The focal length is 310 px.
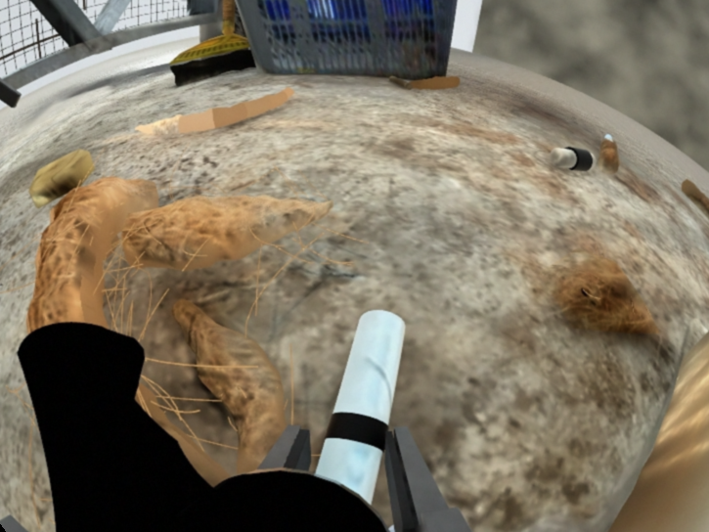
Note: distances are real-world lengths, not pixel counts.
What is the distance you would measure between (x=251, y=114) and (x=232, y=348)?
305 millimetres

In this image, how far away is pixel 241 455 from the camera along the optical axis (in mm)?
79

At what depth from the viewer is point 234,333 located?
0.109 metres

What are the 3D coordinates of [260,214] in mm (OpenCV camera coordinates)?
(-46, -25, 144)

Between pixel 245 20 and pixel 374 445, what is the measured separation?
61.8 centimetres

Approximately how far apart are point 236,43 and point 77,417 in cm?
74.3

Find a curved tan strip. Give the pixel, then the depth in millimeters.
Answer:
[181, 123], 271 millimeters

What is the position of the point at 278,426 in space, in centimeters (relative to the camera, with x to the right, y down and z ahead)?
(-2.5, 5.2, 8.7)

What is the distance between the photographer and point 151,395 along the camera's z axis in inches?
2.80

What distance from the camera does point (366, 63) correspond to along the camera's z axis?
521 mm

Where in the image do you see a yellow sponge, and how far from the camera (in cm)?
(60, 183), 18.3 cm

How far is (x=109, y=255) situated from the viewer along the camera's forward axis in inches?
5.68

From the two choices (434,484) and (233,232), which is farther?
(233,232)

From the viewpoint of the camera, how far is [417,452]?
0.069 m

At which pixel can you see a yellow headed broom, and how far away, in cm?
[202,69], 50.0 cm

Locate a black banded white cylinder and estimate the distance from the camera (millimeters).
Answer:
(581, 158), 295 millimeters

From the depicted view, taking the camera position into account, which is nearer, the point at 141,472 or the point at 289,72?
the point at 141,472

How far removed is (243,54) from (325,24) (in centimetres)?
23.8

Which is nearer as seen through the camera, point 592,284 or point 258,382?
point 258,382

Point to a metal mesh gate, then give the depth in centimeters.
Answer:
[204, 11], 55.9 centimeters

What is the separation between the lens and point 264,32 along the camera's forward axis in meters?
0.426

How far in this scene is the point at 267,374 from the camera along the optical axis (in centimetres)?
10.0
